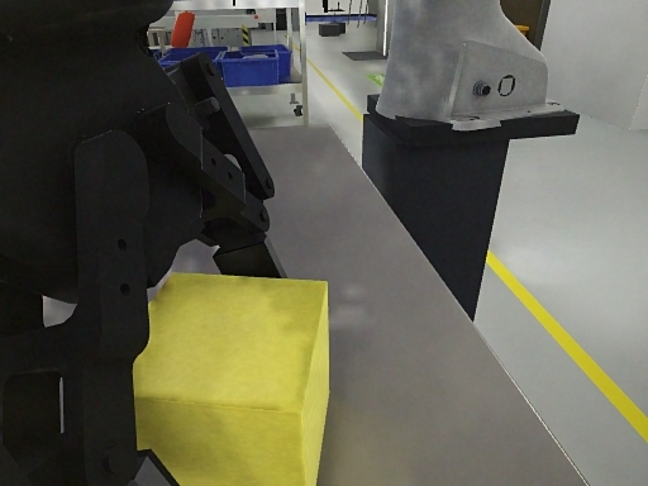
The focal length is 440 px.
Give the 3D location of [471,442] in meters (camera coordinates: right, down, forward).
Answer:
(0.056, 0.075, 0.166)

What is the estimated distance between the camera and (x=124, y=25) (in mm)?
101

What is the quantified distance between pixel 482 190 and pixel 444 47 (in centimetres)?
17.7

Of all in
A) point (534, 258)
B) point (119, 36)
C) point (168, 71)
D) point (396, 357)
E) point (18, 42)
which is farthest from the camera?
point (534, 258)

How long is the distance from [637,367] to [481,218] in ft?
3.442

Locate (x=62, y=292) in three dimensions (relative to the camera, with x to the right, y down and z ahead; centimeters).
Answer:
(-5.6, 1.1, 9.3)

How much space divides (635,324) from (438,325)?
5.023 ft

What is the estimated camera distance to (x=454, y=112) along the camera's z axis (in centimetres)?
48.8

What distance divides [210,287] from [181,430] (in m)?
0.051

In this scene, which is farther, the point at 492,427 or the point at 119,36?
the point at 492,427

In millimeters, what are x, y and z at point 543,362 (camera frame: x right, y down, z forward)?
(637, 347, 1275)

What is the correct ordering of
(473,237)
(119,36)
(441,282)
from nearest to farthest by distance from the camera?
(119,36), (441,282), (473,237)

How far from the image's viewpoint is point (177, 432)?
120mm

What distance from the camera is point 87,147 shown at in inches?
3.42

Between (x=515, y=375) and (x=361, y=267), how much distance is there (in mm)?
1150

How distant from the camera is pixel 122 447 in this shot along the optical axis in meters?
0.080

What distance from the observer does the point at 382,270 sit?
0.268 metres

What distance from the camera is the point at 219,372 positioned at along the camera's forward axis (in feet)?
0.398

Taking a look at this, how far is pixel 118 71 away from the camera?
0.108 metres

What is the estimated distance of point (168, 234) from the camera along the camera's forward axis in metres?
0.111

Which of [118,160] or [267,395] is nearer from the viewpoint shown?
[118,160]

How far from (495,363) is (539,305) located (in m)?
1.466

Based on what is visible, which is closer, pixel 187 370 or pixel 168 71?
pixel 187 370
